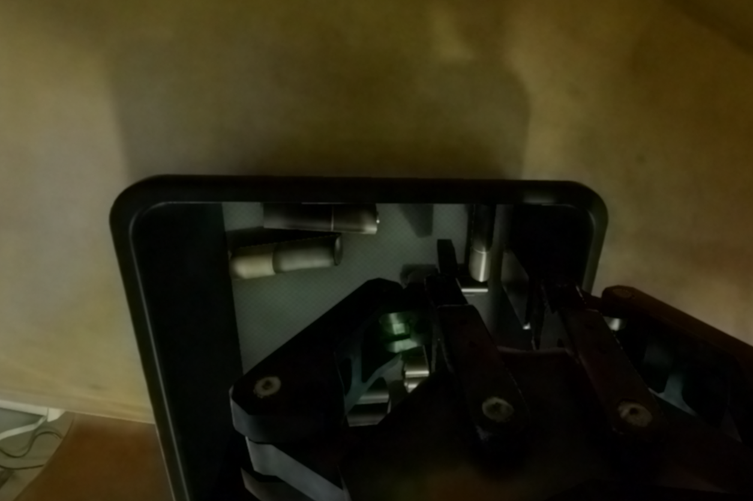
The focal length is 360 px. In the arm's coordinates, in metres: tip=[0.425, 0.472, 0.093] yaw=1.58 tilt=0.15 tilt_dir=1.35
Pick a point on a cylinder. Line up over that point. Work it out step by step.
Cylinder: pixel (478, 252)
Spot straight below the gripper: (465, 242)
Gap right in the image ≈ 0.004 m
Gap up in the image ≈ -0.001 m
Image right, in the arm's axes = (cos(yaw), sin(yaw)) = (cos(1.58), sin(1.58)) = (-0.009, 1.000)
Image up, in the arm's axes = (-sin(yaw), cos(yaw)) = (-1.000, -0.009)
Move = gap right * image right + gap up * image up = 0.004 * (-0.009, 1.000) + (-0.001) * (-1.000, -0.009) = (0.001, 0.004) m
Goal = tip + move = (0.425, 0.472) + (0.001, 0.004) = (0.426, 0.476) m
Length of the move = sqrt(0.001^2 + 0.004^2) = 0.004 m
Lined up to begin with (within 0.02 m)? 0.004 < 0.02, so yes
